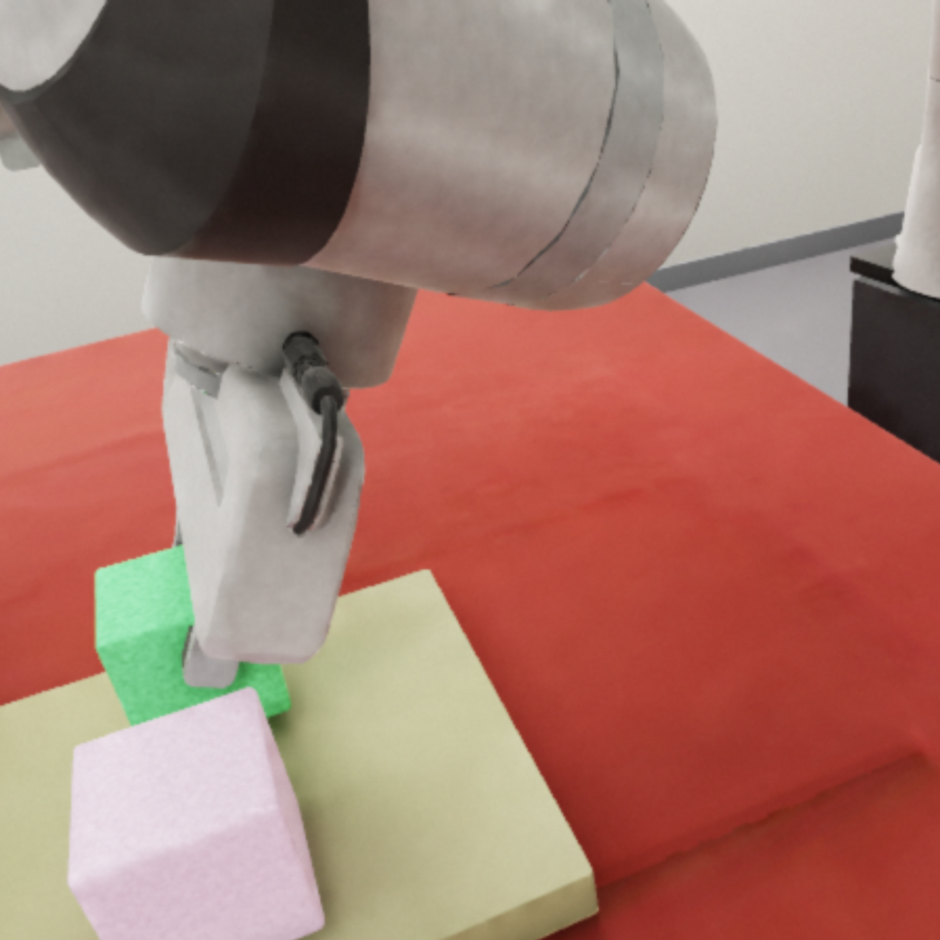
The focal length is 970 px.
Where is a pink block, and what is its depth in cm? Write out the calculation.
Position in the image: (229, 823)
Opposite edges: (71, 888), (296, 805)
Span in pixels = sqrt((296 - 71)**2 + (888 - 805)**2) = 240 px
Real span ~ 6.8 cm
Distance from the camera = focal length * real span / span in pixels = 970 * 6.8 / 240 = 27.5 cm
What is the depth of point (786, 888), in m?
0.328
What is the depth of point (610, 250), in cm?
25.3
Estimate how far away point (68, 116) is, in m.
0.172
